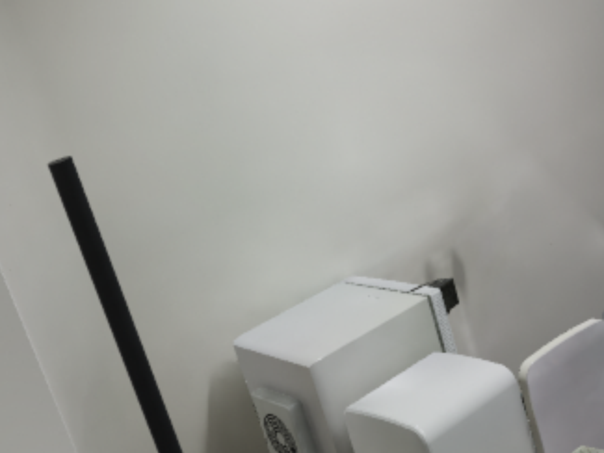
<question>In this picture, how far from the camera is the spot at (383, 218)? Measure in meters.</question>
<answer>2.55m</answer>
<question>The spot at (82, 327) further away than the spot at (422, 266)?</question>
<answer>no</answer>
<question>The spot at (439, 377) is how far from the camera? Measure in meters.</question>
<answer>2.04m</answer>
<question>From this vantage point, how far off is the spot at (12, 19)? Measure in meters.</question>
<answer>2.14m</answer>
